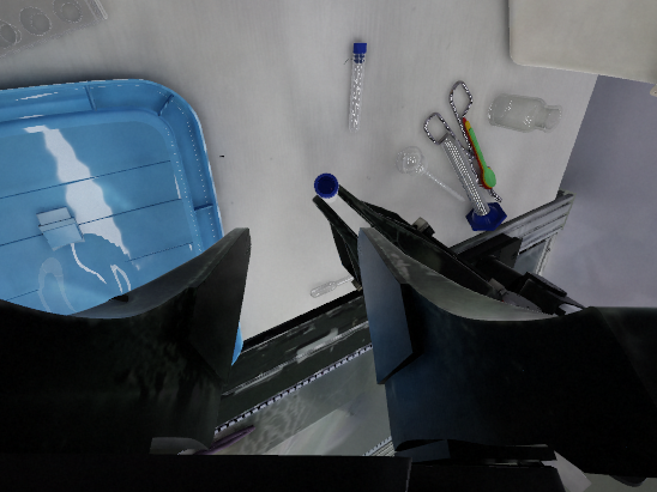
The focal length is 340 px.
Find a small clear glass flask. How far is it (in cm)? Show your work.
Position in the image: (531, 108)
Endpoints: (521, 132), (527, 95)
Size in the image = sqrt((527 - 521)**2 + (132 - 95)**2) = 37 px
Real size ~ 4.6 cm
Distance from the camera = focal length * real size / size in the image = 340 * 4.6 / 37 = 42.3 cm
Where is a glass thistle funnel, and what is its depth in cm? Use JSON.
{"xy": [409, 157], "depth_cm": 42.4}
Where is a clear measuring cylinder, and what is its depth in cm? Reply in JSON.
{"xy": [478, 216], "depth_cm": 51.6}
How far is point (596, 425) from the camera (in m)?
0.031
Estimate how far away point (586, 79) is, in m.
0.548
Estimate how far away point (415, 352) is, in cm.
7.7
